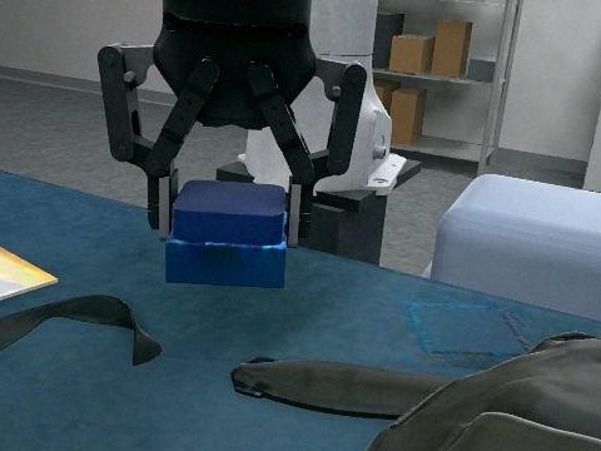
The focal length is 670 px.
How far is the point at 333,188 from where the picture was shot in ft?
2.27

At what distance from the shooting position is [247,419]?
0.34m

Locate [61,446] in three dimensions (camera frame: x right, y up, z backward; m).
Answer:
(-0.110, -0.102, -0.316)

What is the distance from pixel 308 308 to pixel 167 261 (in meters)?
0.14

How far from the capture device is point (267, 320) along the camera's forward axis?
444mm

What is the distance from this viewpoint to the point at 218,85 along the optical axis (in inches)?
13.69

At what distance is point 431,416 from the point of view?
30.4cm

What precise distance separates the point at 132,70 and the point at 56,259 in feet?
0.70

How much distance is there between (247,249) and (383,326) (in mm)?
135

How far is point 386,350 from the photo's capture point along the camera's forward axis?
418 millimetres

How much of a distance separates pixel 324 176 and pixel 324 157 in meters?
0.01

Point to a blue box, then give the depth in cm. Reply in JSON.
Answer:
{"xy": [236, 236], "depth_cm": 35.6}

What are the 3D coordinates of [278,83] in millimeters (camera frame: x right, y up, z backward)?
(-11, 73, -347)

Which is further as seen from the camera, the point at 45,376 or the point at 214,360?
the point at 214,360

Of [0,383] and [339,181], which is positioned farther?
[339,181]

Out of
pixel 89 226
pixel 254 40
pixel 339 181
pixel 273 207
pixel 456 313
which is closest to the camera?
pixel 254 40

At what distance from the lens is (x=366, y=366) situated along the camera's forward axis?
0.39 meters

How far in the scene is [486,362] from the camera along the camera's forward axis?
16.21 inches
